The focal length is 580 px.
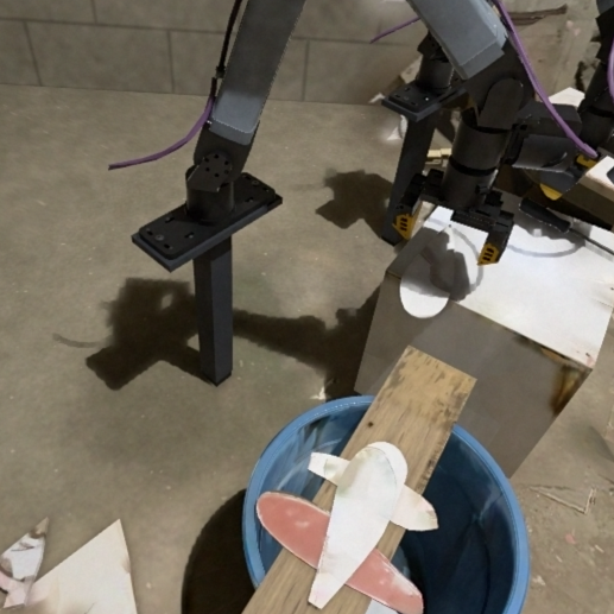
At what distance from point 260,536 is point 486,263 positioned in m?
0.45

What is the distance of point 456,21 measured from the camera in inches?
21.67

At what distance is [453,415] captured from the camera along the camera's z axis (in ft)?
2.38

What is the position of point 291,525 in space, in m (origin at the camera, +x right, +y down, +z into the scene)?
(-0.016, 0.229, 0.614)

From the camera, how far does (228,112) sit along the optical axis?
647 millimetres

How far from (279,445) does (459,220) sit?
1.151 feet

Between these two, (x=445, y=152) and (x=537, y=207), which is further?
(x=445, y=152)

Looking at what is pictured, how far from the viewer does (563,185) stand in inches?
33.50

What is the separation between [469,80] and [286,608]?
553mm

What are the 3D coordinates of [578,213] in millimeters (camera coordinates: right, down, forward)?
(677, -234, 1444)

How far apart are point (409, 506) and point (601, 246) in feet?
1.78

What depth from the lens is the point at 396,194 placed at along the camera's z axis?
127.2 centimetres

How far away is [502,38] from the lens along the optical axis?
0.56 m

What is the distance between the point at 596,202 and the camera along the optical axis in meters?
1.40

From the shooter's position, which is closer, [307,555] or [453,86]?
[307,555]

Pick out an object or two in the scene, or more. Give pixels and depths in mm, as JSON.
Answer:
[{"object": "white teardrop-shaped cutout", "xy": [380, 486], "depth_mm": 649}, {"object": "jagged offcut", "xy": [17, 581], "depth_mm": 811}, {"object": "black handled screwdriver", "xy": [548, 217], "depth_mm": 943}]

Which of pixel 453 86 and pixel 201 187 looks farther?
pixel 453 86

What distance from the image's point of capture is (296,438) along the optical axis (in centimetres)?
71.7
